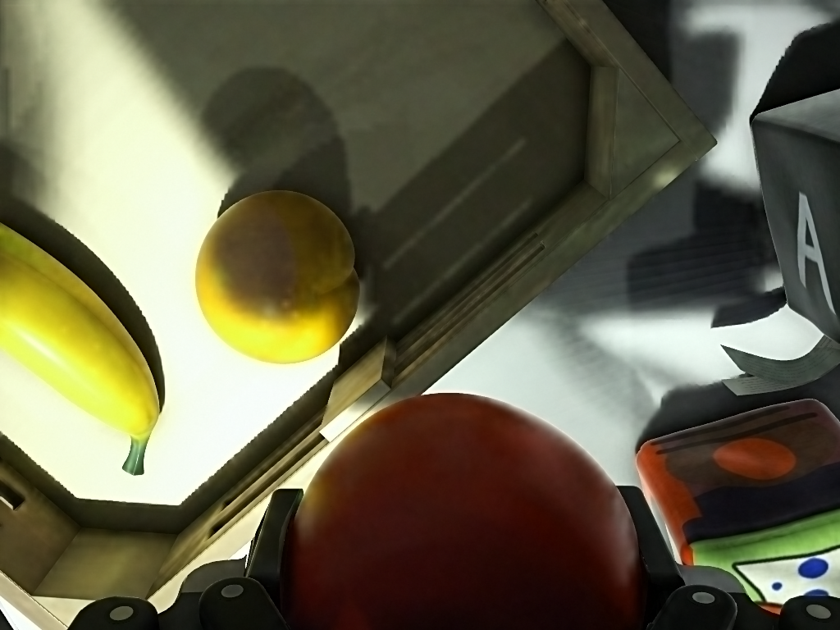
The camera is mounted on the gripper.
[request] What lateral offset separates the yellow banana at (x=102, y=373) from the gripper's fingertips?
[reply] 12.5 centimeters to the left
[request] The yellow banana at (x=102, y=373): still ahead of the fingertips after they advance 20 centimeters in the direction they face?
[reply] no
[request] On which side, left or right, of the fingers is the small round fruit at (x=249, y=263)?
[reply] left
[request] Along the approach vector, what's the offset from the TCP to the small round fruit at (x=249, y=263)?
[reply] about 8.9 centimeters
